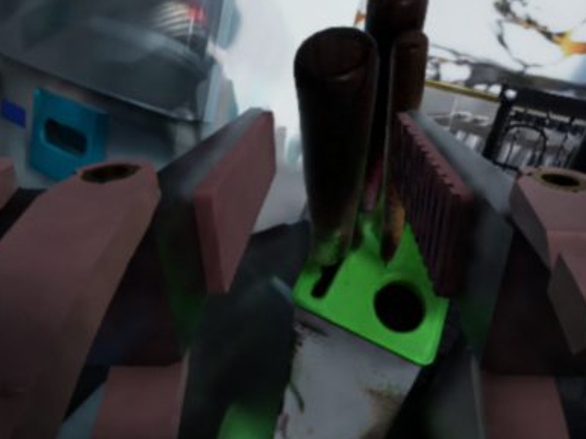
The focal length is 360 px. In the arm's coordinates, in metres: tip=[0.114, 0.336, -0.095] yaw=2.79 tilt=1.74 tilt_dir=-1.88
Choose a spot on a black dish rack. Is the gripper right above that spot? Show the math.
Black dish rack: at (533, 96)
Spot straight below the gripper: (330, 156)
Error right in the image ≈ 0.150 m
Error up in the image ≈ 0.190 m
Image right, in the arm's axes = (cos(yaw), sin(yaw)) = (cos(2.79), sin(2.79)) = (-0.939, 0.344)
Image up, in the arm's axes = (-sin(yaw), cos(yaw)) = (-0.344, -0.939)
Move = error right * image right + error up * image up = 0.150 * (-0.939, 0.344) + 0.190 * (-0.344, -0.939) = (-0.206, -0.127) m
Target = tip + move = (0.114, 0.336) + (-0.206, -0.127) = (-0.092, 0.209) m
Length of the move = sqrt((-0.206)^2 + (-0.127)^2) = 0.242 m
Lined up (within 0.02 m)? 0.242 >= 0.02, so no
